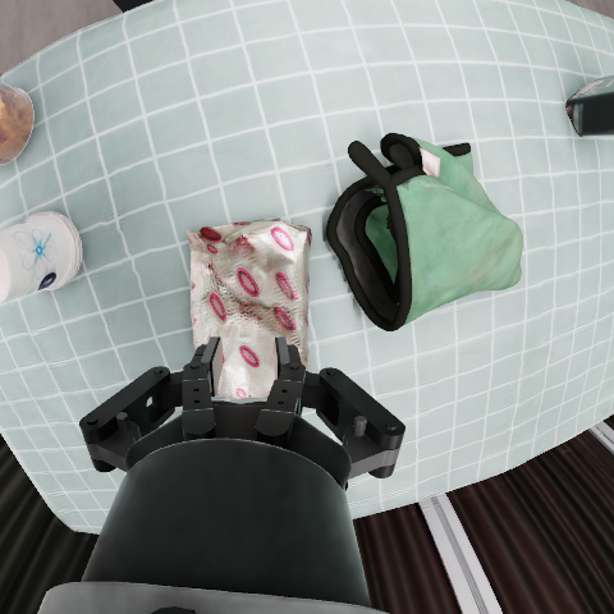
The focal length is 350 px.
To be level with pixel [294, 24], the gripper must still advance 9.9 cm.
Lining the jaws up with the dark green tin near [606, 115] requires a translation of 34.2 cm right and 21.4 cm up.
The sideways correction needed to align the end effector with pixel [294, 24] is 3.6 cm right.
To line up with the clear jar near [3, 149], the gripper must shift left.
